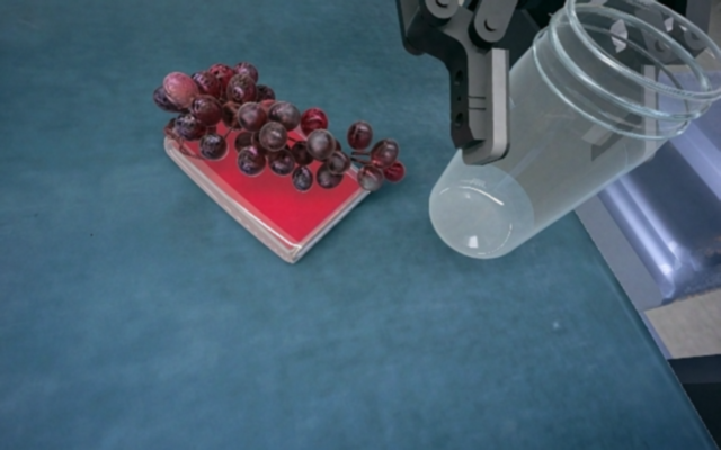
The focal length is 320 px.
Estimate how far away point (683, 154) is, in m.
0.320
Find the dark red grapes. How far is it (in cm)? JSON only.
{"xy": [248, 113], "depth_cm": 18.1}
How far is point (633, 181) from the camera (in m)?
0.363
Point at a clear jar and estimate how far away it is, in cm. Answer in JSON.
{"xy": [606, 93], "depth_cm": 8.9}
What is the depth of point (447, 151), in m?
0.284
